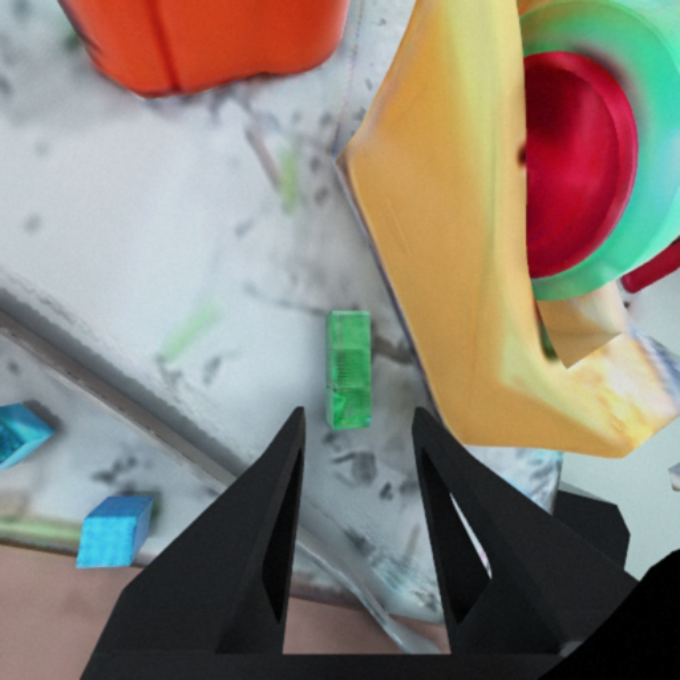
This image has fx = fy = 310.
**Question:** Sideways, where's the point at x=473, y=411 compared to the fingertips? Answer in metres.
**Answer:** Right: 0.061 m.

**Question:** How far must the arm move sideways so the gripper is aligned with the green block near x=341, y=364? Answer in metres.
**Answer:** Left: 0.007 m.

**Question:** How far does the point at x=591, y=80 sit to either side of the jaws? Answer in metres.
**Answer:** Right: 0.060 m.

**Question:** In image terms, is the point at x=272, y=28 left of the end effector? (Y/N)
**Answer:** Y.

